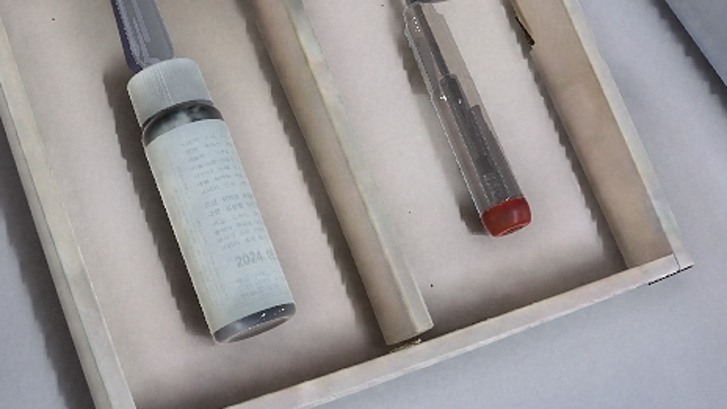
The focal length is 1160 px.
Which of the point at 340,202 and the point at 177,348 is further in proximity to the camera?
the point at 340,202

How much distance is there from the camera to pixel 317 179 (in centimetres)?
34.6

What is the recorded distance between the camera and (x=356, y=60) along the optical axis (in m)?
0.36

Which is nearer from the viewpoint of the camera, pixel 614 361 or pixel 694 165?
pixel 614 361

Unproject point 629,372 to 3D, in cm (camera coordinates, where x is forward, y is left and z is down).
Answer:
(36.1, -8.2, 5.2)

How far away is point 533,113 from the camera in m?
0.38

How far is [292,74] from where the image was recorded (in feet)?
1.13

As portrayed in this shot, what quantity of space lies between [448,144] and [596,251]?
0.06 metres

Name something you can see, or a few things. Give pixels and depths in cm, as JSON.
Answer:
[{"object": "small bottle", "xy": [206, 155], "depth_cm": 30.9}, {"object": "clear plastic spoon", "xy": [132, 10], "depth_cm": 33.9}]

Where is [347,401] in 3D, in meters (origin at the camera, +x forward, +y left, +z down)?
(0.328, 0.005, 0.056)

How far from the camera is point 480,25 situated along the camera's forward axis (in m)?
0.38

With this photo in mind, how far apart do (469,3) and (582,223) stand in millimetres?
82

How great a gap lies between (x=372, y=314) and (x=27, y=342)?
98mm

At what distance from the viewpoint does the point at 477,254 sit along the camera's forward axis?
0.35 metres

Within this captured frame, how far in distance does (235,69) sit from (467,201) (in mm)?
82

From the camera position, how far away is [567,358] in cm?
35.6

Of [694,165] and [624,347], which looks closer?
[624,347]

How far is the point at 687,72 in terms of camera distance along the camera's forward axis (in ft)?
1.34
